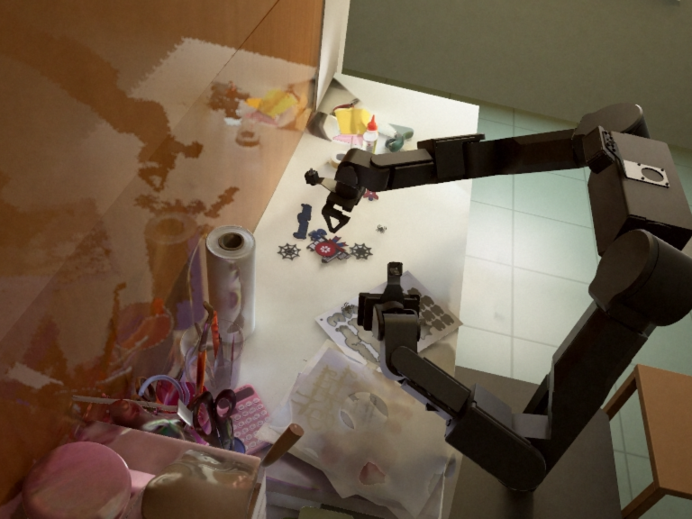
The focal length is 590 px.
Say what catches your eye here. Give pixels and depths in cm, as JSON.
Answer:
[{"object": "white roll", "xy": [232, 251], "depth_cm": 114.2}, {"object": "brown rod", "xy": [293, 432], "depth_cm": 80.9}]

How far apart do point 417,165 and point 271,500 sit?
758 millimetres

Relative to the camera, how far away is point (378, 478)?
3.246 feet

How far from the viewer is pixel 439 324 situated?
140.5cm

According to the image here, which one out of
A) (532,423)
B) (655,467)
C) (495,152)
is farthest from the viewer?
(655,467)

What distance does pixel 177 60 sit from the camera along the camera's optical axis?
875 mm

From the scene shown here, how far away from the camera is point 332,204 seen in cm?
137.6

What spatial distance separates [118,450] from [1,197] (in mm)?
396

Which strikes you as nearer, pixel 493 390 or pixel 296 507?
pixel 296 507

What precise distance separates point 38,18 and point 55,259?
258mm

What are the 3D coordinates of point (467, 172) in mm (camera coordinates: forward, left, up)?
(1387, -291, 209)

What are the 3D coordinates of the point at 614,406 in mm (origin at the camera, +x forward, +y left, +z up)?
(1882, -890, -489)

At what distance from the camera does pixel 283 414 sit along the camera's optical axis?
105.5cm

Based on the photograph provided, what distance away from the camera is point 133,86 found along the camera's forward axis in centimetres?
76.9

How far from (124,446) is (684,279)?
0.824 meters

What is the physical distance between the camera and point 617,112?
113.5 centimetres

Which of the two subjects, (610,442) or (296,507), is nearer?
(296,507)

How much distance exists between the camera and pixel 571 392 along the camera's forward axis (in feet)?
2.975
